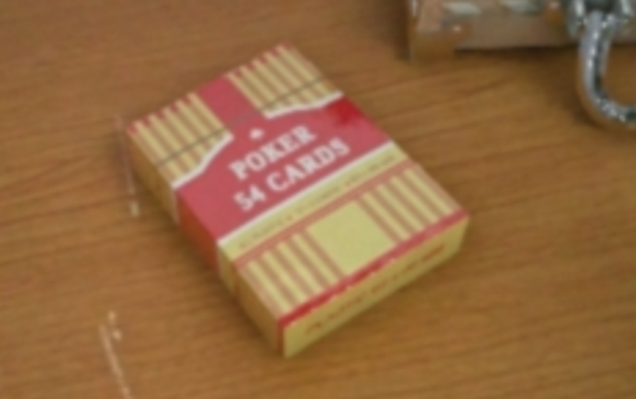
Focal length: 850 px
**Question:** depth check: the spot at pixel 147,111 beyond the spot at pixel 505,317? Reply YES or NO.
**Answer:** YES.

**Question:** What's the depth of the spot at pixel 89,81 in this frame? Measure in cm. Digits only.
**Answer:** 31.5

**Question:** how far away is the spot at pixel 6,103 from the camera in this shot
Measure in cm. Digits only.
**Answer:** 30.7

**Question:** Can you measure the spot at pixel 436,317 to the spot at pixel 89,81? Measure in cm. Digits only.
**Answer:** 15.5

